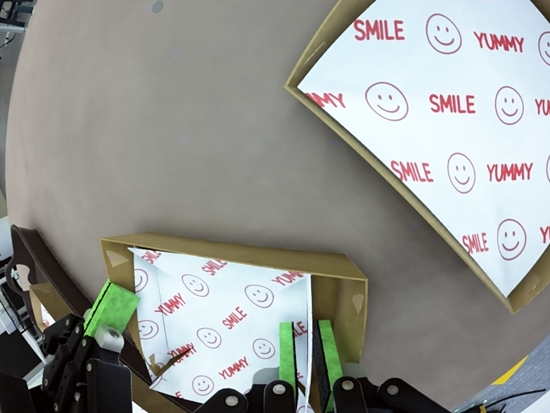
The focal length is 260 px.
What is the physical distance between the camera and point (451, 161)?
0.088 m

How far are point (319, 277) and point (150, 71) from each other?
0.150 meters

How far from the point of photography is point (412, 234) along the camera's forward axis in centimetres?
11.2

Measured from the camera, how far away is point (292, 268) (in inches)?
3.75

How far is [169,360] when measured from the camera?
173mm

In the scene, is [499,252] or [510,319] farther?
[510,319]

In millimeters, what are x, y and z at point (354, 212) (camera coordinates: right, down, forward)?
(38, 3, 117)

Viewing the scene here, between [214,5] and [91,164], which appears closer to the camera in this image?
[214,5]

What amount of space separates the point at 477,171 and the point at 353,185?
61mm

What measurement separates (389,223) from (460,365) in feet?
0.445

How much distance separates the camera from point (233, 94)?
0.115 m

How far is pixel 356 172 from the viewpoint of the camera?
11.1 centimetres

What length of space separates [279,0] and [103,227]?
0.642 feet

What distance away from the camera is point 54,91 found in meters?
0.149

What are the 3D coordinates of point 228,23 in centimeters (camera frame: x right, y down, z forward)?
(-2.4, -9.1, 10.4)

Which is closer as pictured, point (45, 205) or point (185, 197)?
point (185, 197)

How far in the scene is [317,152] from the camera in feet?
0.371
